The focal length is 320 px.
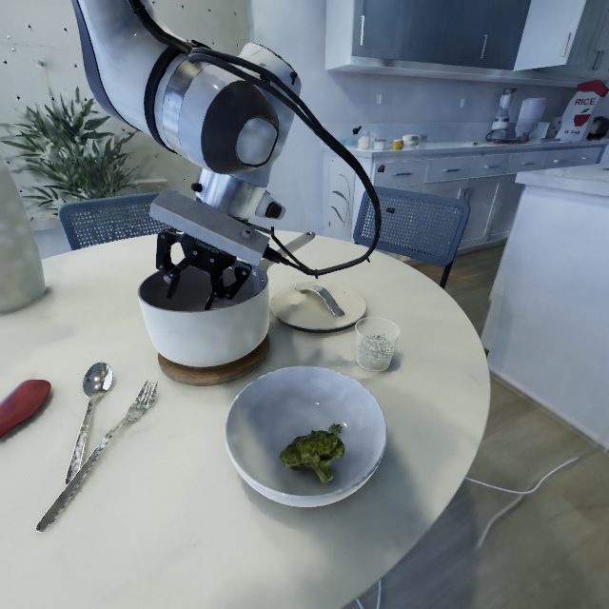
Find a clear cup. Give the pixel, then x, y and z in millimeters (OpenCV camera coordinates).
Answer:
[373,361], at (107, 88, 502)

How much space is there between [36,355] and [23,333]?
9.4 cm

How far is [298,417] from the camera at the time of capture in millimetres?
418

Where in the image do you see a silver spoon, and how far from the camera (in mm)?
(98,386), 474 mm

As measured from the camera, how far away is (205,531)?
12.23 inches

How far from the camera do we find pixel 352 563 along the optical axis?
0.289 m

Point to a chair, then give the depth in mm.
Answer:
(406, 196), 1364 mm

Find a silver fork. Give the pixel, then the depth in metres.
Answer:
(136, 411), 0.435 metres

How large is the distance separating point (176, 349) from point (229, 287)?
0.401 feet

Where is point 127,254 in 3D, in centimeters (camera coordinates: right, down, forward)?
(-52.0, -14.7, 95.0)

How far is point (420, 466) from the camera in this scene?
372mm

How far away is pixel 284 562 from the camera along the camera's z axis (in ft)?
0.949

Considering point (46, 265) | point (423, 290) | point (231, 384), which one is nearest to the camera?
point (231, 384)

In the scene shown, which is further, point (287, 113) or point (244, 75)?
point (287, 113)

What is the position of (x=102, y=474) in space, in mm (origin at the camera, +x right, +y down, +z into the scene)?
(-226, 190, 360)

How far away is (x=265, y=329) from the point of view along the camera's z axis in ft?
1.735

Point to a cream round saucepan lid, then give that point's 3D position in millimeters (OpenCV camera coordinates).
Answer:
(313, 306), at (18, 5, 655)

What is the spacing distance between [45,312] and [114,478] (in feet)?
1.560

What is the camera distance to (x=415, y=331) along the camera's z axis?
613mm

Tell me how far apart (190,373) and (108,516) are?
20.0cm

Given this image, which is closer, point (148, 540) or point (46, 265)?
point (148, 540)

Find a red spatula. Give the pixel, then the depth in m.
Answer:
(16,402), 0.431 m

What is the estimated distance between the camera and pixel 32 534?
0.307 meters
